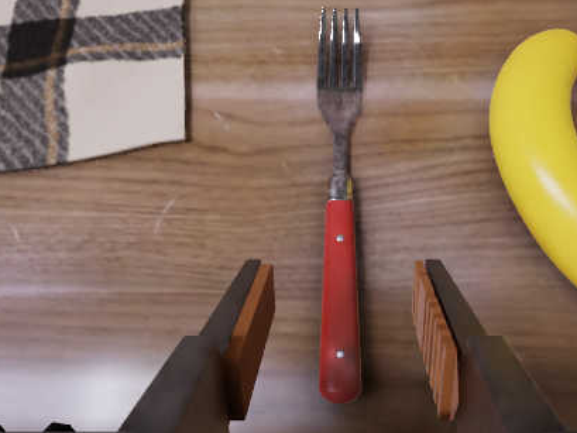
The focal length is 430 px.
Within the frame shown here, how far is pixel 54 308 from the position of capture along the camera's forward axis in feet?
0.692

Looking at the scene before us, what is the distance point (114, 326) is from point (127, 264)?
1.11 inches

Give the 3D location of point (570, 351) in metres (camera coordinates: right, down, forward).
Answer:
(0.124, 0.060, 0.176)

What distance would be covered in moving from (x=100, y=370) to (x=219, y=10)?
0.202 metres

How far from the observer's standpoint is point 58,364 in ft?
0.664

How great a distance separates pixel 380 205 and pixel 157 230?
0.358 feet

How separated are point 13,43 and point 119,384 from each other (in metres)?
0.198

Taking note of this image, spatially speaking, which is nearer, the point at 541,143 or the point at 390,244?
the point at 541,143

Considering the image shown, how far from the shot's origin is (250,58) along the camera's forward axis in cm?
24.6

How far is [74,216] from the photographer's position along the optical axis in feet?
0.739

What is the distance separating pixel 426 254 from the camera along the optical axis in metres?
0.198

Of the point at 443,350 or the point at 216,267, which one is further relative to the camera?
the point at 216,267

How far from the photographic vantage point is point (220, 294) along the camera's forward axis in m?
0.204

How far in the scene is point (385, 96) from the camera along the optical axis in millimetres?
228

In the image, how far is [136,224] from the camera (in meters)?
0.220

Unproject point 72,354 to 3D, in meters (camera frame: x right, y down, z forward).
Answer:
(-0.093, 0.060, 0.203)

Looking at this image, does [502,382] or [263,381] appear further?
[263,381]
